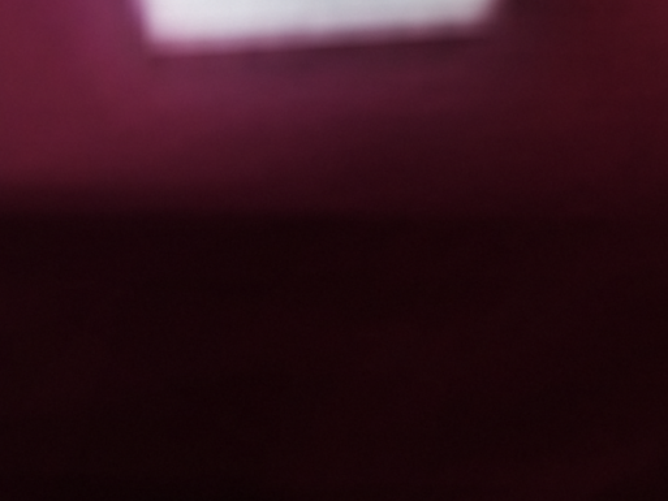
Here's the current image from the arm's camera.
**Compute the depth of the point at <598, 483> in camera coordinates.**
89 mm

**What distance separates the point at <613, 64> from the camera?**
83 mm

**What's the distance between the point at <67, 406> and the point at <261, 431>?**
12 mm

**is the camera less than 50 mm away from the point at <261, 431>
Answer yes or no.**
no

**Range to the point at <600, 354>?**
87 mm

**Need depth of the point at <556, 240> from the camera.**
85 mm

**Compute the depth of the point at <67, 406> in camera coordinates.**
88 mm

**Guess how far the point at <136, 94> is from the lens.**
83 mm

